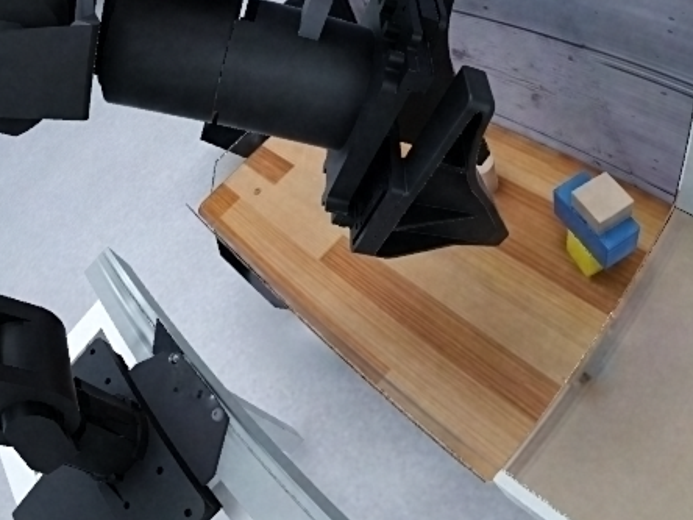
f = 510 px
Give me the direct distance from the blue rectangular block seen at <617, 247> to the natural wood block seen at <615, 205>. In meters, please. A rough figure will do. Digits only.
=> 0.03
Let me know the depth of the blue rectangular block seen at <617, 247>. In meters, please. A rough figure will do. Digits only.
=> 0.28
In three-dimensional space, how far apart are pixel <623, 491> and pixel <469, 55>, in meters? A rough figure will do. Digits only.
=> 0.34
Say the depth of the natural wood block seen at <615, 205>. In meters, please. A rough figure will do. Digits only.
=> 0.27
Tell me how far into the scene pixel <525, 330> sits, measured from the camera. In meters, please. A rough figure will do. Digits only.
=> 0.33
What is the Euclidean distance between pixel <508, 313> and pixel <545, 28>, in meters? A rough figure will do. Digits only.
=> 0.20
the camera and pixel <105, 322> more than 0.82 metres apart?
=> no
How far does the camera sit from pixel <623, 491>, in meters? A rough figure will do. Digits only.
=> 0.25
